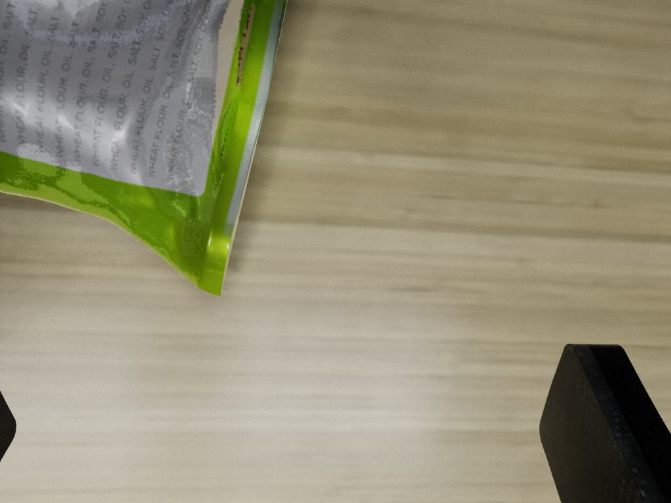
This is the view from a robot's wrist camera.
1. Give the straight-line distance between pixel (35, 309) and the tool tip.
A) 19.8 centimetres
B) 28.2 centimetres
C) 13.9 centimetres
A) 19.8 centimetres
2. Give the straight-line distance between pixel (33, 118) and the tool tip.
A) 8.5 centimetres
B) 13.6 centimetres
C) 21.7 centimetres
B) 13.6 centimetres
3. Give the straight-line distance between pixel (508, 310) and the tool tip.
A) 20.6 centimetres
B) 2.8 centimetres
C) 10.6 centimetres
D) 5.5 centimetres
A) 20.6 centimetres
